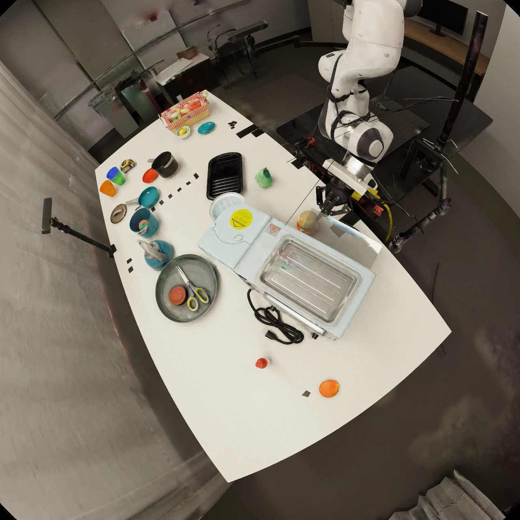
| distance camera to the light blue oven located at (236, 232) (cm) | 65.1 |
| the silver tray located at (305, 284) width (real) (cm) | 15.0 |
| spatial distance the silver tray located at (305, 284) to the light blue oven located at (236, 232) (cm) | 22.9 |
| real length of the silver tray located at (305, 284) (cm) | 22.8 |
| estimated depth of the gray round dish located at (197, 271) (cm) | 87.1 |
